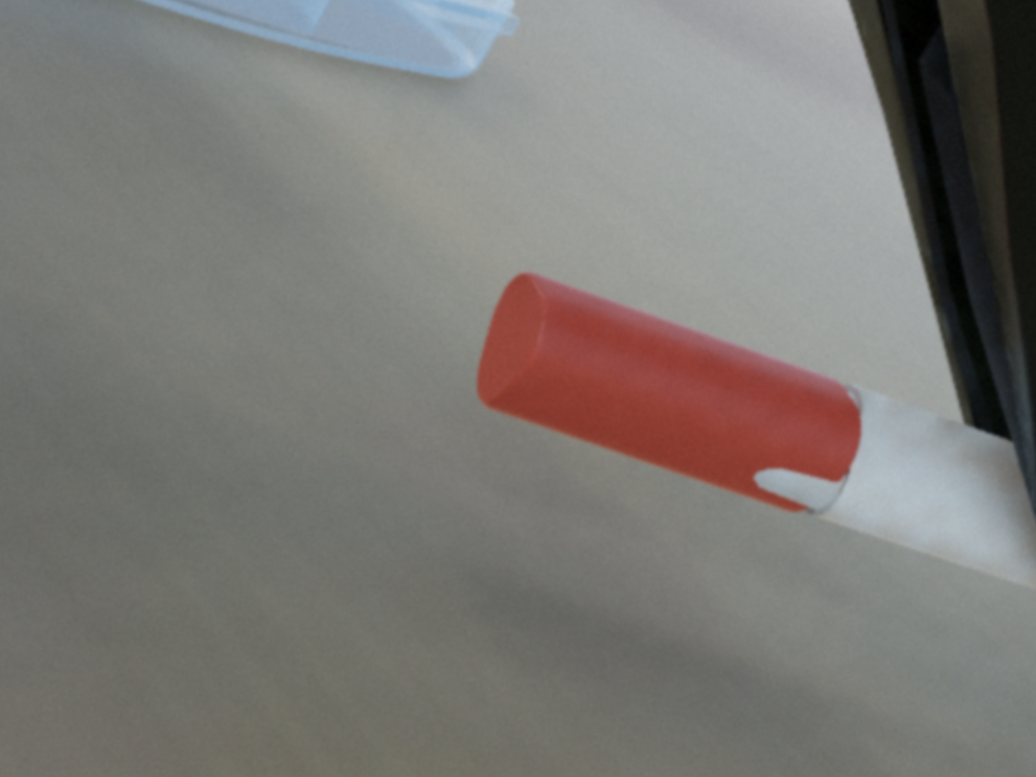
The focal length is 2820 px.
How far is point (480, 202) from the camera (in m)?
0.353
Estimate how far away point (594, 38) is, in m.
0.505
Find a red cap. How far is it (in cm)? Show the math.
Pixel: (783, 419)
Edges: (488, 332), (853, 458)
Span in the image = √((853 - 488)² + (458 - 332)²) = 386 px
Real span ≈ 3.4 cm
Depth = focal length · real span / span in the image = 2820 · 3.4 / 386 = 24.8 cm
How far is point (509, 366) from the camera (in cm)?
23.9
